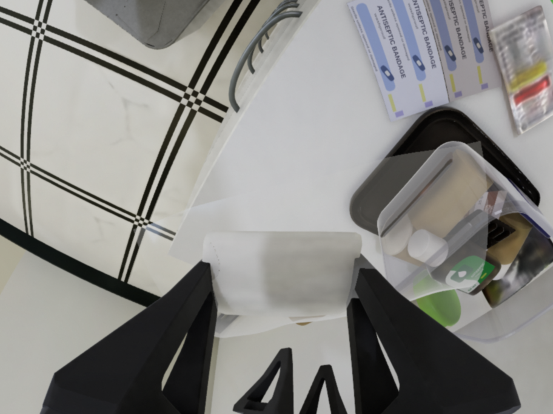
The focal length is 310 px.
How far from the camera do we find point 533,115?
7.14 inches

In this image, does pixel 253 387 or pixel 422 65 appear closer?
pixel 422 65

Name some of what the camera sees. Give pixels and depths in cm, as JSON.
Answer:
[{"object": "clear flat packet", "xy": [530, 98], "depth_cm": 17.3}]

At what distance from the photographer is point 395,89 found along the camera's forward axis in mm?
189

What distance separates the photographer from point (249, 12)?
0.688 metres

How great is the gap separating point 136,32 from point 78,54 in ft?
1.426

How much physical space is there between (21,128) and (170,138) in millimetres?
660

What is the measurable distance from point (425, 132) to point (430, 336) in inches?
7.36

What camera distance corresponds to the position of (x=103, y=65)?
773mm

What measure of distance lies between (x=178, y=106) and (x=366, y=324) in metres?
0.904

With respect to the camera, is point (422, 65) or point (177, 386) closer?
point (177, 386)

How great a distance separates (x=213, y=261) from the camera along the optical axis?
0.342 ft

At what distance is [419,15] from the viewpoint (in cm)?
15.4

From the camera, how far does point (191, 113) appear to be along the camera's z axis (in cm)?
88.4

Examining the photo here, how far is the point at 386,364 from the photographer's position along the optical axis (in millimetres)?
90

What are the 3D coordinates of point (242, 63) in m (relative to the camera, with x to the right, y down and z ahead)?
(-0.032, -0.133, 0.266)

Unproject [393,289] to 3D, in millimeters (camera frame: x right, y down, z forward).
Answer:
(33, 23, 81)

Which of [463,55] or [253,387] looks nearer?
[463,55]
